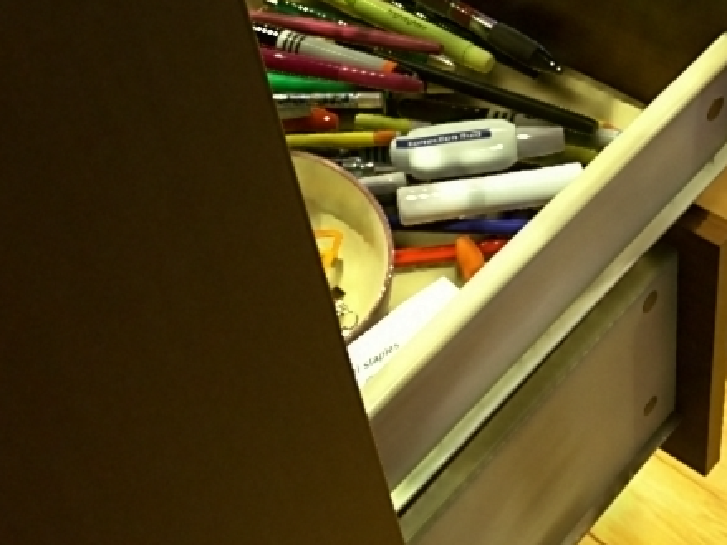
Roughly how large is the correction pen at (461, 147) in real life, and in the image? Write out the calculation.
Physical size ≈ 6.3 cm
Endpoints: (391, 157), (516, 141)
Size in the image = √((516 - 391)² + (157 - 141)²) = 126 px
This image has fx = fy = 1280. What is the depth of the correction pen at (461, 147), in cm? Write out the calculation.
Distance from the camera = focal length × physical size / size in the image = 1280 × 6.3 / 126 = 64.0 cm
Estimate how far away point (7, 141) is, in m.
0.254
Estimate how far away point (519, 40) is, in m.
0.690
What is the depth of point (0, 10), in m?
0.240
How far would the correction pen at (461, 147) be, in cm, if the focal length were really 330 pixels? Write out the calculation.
Distance from the camera = focal length × physical size / size in the image = 330 × 6.3 / 126 = 16.5 cm
